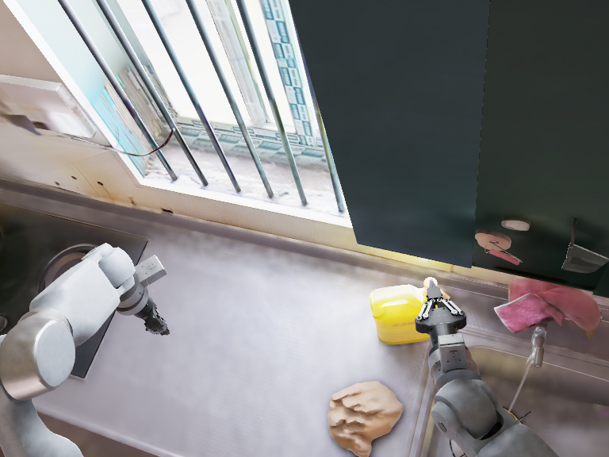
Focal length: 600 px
camera distance: the pink cloth at x=586, y=314 less than the dark cabinet door at x=417, y=99? Return a boolean.
False
Where along the depth axis is the point at x=384, y=201, counting from the camera? Reply in plain English.
Along the camera's viewing axis, the point at x=384, y=201 is 2.9 feet out.
How far is the dark cabinet door at x=417, y=99 from the pink cloth at x=586, y=314? Reply in plain English.
The pink cloth at x=586, y=314 lies at a distance from the dark cabinet door at x=417, y=99 of about 2.6 feet.
